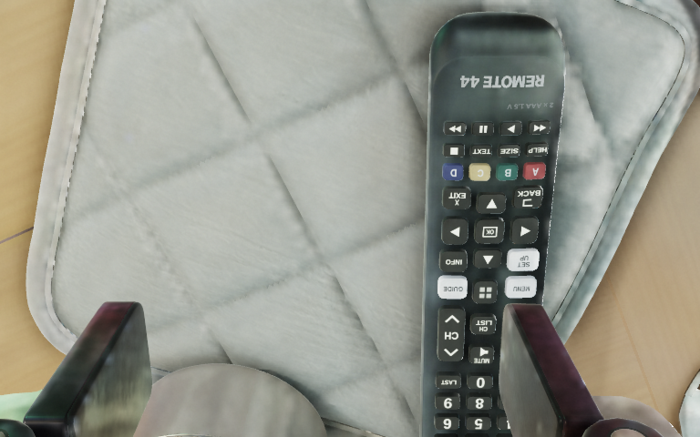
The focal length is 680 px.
1. Does pixel (247, 197) appear on the left or right relative to the tool tip?
left
2. Where do I need to move, side to side and up and down, to be pointing at pixel (170, 106) (centimeters)? Use signs: + is left and down.
5.6, -2.0
3. My fingers vs pixel (218, 228): how far apart, left to right (centimeters)? Positive means left.
4.3
4. How far is pixel (170, 106) beyond where the jaws currently end, along the gripper axis (centimeters)?
10.9
